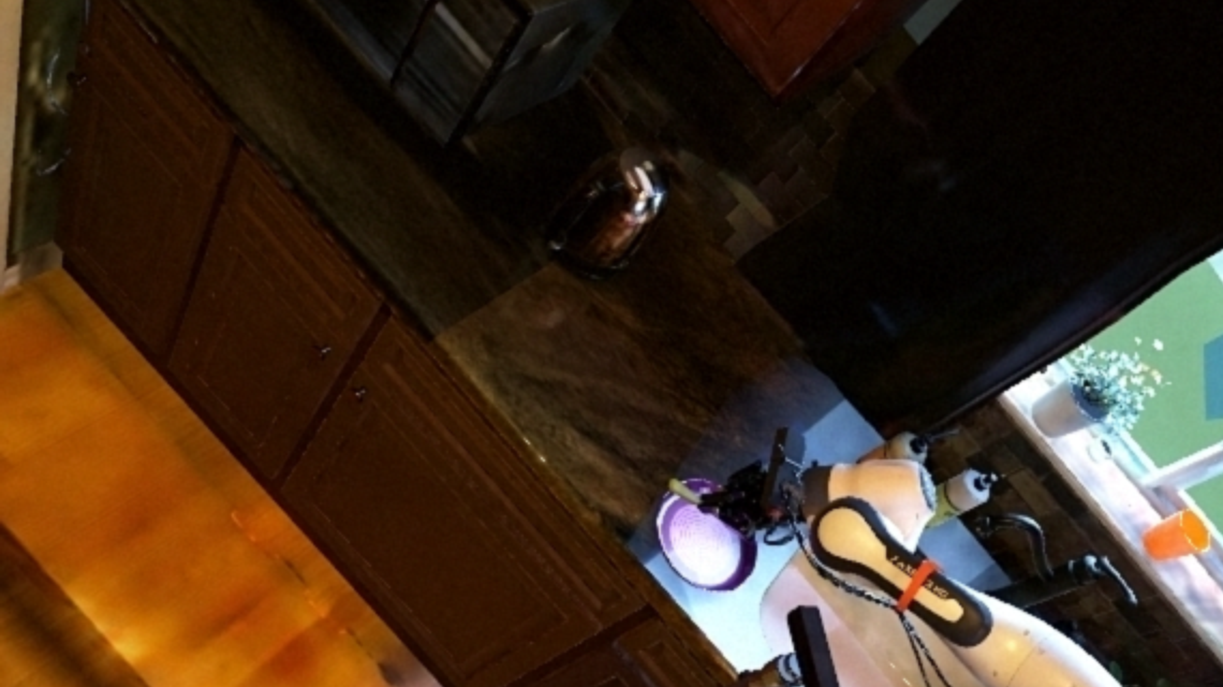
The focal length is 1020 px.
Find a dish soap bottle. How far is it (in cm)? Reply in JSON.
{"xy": [951, 490], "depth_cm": 174.2}
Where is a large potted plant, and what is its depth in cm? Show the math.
Pixel: (1054, 413)
Opposite edges: (1069, 373), (1130, 421)
Apparent size = sqrt((1130 - 1069)**2 + (421 - 373)**2) = 78 px
True size ~ 12.5 cm
Depth = focal length * true size / apparent size = 1020 * 12.5 / 78 = 163.5 cm
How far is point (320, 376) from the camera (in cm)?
171.9
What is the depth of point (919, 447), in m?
1.747
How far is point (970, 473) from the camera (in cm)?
173.6
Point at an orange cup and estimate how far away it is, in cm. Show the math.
Pixel: (1187, 531)
Opposite edges: (1143, 547), (1205, 526)
Apparent size = sqrt((1205 - 1143)**2 + (547 - 526)**2) = 65 px
True size ~ 10.7 cm
Depth = focal length * true size / apparent size = 1020 * 10.7 / 65 = 167.9 cm
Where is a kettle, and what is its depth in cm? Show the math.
Pixel: (619, 209)
Opposite edges: (565, 268), (654, 156)
Apparent size = sqrt((654 - 565)**2 + (268 - 156)**2) = 143 px
True size ~ 23.4 cm
Depth = focal length * true size / apparent size = 1020 * 23.4 / 143 = 166.9 cm
